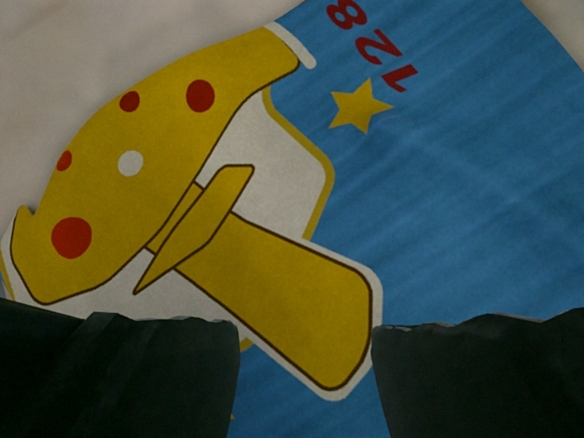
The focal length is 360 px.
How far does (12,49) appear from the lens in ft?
0.760

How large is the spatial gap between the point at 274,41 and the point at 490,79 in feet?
0.334

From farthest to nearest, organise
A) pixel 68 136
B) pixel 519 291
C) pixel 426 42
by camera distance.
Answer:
1. pixel 68 136
2. pixel 426 42
3. pixel 519 291

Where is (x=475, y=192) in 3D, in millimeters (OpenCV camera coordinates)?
(73, -11, 142)

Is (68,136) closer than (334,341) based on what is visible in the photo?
No

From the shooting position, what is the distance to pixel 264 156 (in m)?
0.171

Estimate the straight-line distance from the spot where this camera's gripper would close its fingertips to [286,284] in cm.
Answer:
7.1

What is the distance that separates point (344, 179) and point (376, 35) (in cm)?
7.2

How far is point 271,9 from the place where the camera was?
0.191 m

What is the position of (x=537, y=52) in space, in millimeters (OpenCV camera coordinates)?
(101, -69, 147)

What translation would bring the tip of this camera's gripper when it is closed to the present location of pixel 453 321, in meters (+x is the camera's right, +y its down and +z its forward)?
(0.060, 0.016, 0.051)

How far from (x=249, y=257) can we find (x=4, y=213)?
156mm

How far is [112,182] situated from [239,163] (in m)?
0.071

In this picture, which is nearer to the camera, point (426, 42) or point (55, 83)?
point (426, 42)

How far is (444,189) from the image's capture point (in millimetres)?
147

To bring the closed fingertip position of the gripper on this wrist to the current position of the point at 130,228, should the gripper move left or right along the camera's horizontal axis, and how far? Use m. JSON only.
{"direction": "left", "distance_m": 0.085}

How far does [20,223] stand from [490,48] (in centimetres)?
25.1

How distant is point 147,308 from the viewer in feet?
0.563

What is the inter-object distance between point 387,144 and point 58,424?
14.7 cm

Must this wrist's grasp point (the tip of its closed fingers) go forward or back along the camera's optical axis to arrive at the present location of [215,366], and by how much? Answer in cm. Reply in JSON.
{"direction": "back", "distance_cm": 2.2}

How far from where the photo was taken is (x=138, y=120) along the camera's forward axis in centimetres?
19.0

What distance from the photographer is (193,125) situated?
18.4cm

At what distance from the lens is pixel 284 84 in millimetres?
176

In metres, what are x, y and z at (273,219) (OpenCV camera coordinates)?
(-0.009, 0.000, 0.165)

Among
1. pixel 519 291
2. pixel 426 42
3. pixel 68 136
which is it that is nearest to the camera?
pixel 519 291

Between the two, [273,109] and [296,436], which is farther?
[273,109]

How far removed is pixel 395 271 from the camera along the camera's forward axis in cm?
14.8
